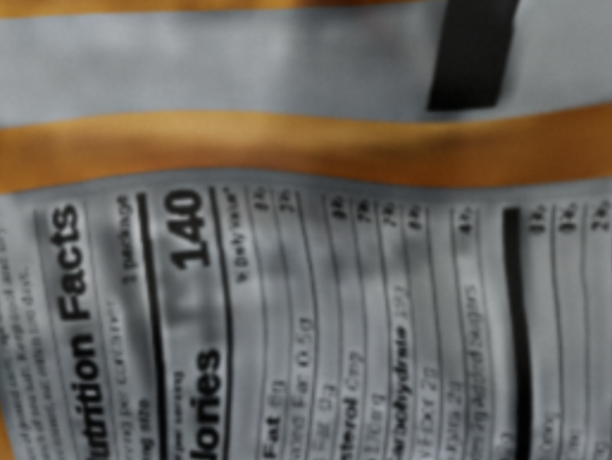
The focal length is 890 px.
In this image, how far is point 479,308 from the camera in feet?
0.383

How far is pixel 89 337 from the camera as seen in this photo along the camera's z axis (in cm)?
11.6

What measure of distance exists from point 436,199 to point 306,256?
16 millimetres

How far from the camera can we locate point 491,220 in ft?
0.379

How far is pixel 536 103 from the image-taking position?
4.30 inches

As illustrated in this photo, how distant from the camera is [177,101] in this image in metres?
0.106

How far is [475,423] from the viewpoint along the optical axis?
0.120m

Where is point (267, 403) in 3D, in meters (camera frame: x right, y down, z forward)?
(-0.005, 0.023, 0.117)

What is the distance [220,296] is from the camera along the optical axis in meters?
0.111

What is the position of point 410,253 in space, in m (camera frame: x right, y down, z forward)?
(0.012, 0.003, 0.112)

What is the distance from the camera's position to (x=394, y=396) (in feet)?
0.384

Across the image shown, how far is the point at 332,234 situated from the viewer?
0.357 ft

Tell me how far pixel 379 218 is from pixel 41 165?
0.042 meters

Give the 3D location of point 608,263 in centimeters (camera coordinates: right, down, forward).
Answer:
(3.6, 0.5, 11.9)
